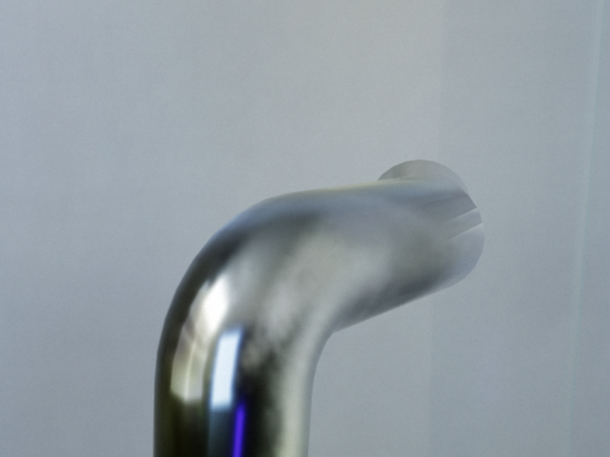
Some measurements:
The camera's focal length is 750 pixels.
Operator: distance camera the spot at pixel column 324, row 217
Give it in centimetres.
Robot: Looks like 9.0 cm.
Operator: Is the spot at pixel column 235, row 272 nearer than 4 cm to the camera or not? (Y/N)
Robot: N
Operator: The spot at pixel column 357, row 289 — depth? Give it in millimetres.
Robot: 91 mm, roughly.
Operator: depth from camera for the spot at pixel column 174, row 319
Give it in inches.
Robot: Somewhere near 3.3 in.
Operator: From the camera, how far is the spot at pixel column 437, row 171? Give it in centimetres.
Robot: Roughly 12.7 cm.
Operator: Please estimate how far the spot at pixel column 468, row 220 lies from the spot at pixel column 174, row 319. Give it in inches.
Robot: The distance is about 2.0 in.
